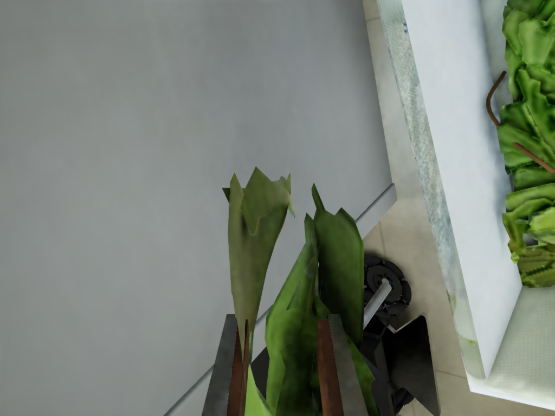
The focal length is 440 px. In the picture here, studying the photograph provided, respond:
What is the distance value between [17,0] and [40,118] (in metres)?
0.09

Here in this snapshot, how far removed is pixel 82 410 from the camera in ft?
1.30

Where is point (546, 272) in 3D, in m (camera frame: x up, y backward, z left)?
(-0.106, -0.723, -0.441)

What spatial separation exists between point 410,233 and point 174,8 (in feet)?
2.16

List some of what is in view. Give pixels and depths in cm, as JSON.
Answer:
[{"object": "thin brown rod", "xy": [495, 121], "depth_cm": 60.7}]

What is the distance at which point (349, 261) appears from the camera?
13.9 centimetres

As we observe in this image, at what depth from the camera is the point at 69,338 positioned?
38.3cm

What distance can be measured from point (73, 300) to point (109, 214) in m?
0.08

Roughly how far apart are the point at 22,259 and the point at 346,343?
31.7cm

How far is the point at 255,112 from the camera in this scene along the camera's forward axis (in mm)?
559

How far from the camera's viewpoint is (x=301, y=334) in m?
0.17

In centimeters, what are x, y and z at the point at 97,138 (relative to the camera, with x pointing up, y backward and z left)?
(6.2, -39.5, 16.2)

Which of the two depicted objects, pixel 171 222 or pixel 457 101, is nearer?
pixel 171 222

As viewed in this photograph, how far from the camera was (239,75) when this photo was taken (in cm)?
53.3

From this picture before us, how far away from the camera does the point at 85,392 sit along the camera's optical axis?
39.7 cm

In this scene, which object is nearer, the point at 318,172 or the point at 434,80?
the point at 434,80

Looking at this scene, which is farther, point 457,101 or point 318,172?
point 318,172

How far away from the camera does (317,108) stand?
2.190 ft
